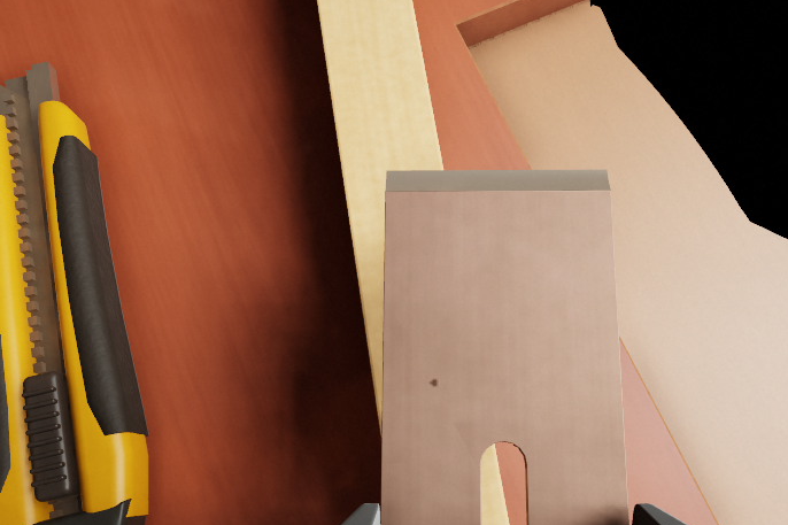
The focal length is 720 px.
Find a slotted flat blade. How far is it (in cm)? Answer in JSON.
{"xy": [479, 265], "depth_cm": 13.4}
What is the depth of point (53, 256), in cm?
20.6
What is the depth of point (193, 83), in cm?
24.0
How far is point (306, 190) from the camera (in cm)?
23.0
